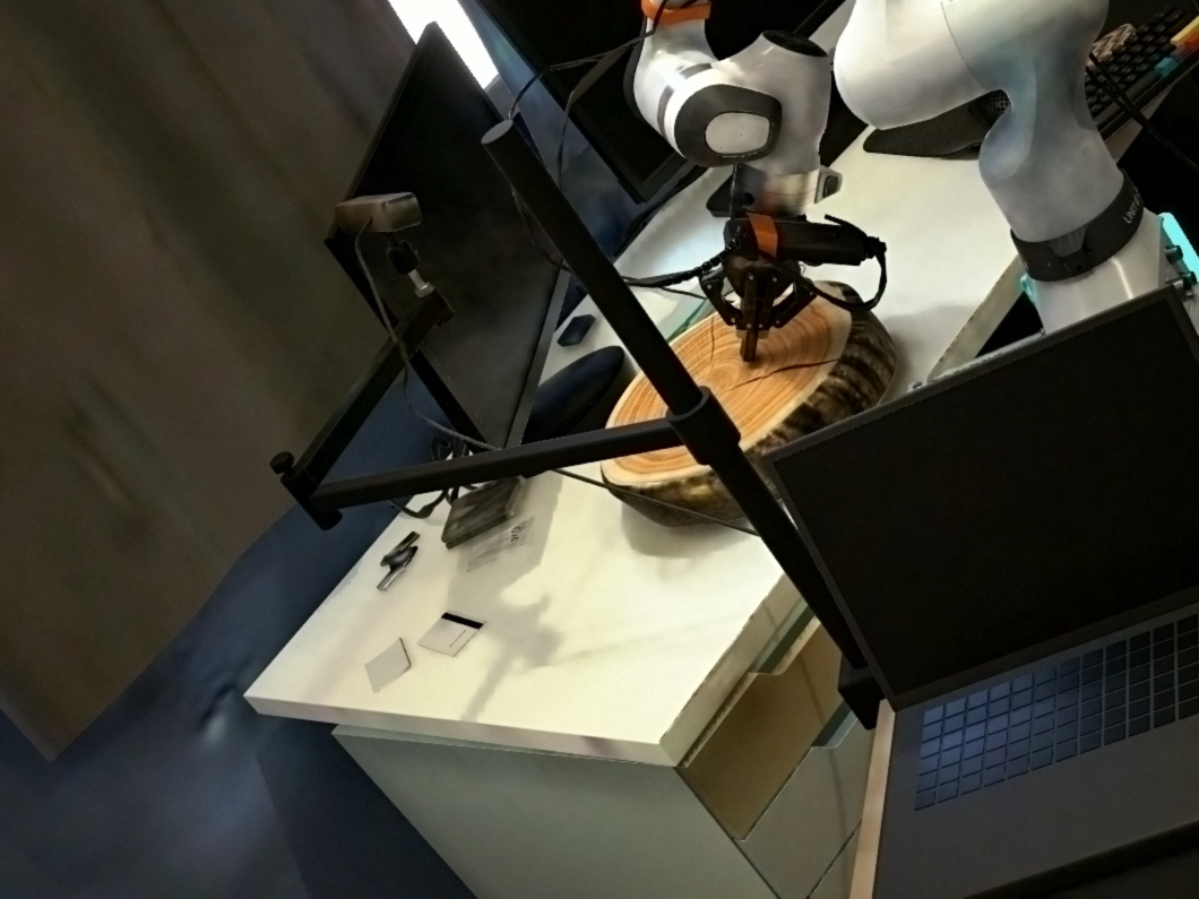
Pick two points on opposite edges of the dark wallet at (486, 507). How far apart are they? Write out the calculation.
True size ≈ 10.4 cm
Edges: (443, 529), (523, 489)
Size in the image = √((523 − 443)² + (529 − 489)²) = 89 px
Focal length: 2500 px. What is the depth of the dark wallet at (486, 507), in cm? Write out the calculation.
Depth = focal length × true size ÷ size in the image = 2500 × 10.4 ÷ 89 = 292.1 cm
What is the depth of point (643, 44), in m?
2.57
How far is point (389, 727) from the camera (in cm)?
271.5
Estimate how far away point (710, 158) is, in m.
2.49
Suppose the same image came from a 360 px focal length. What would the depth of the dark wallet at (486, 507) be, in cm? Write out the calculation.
Depth = focal length × true size ÷ size in the image = 360 × 10.4 ÷ 89 = 42.1 cm
